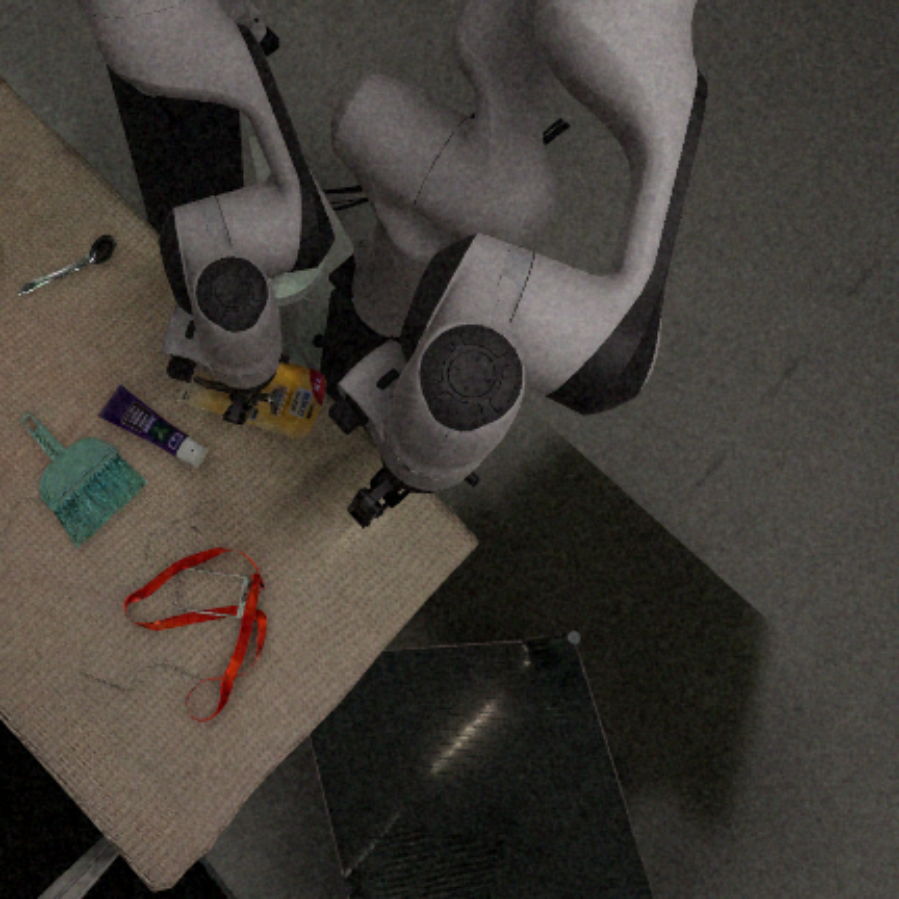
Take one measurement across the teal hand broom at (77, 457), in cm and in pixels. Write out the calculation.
Physical size ≈ 10.3 cm
Edges: (39, 491), (98, 439)
Size in pixels = √((98 − 39)² + (491 − 439)²) = 79 px
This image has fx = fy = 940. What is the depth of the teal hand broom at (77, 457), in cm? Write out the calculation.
Distance from the camera = focal length × physical size ÷ size in pixels = 940 × 10.3 ÷ 79 = 122.6 cm
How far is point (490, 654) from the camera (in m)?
1.502
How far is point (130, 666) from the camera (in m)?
1.198
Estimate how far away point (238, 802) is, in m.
1.163
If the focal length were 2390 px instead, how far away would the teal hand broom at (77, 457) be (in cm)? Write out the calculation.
Distance from the camera = focal length × physical size ÷ size in pixels = 2390 × 10.3 ÷ 79 = 311.6 cm
